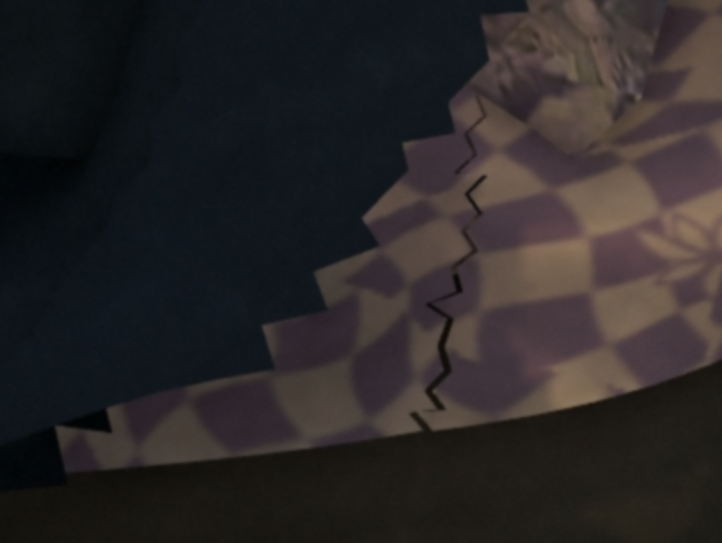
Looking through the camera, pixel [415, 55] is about 44 centimetres away.
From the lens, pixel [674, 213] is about 51 centimetres away.
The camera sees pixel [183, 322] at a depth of 40 centimetres.
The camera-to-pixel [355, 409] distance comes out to 50 centimetres.
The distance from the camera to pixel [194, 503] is 54 centimetres.
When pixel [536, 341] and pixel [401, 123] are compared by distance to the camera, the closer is pixel [401, 123].
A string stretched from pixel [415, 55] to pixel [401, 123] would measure 2 centimetres.
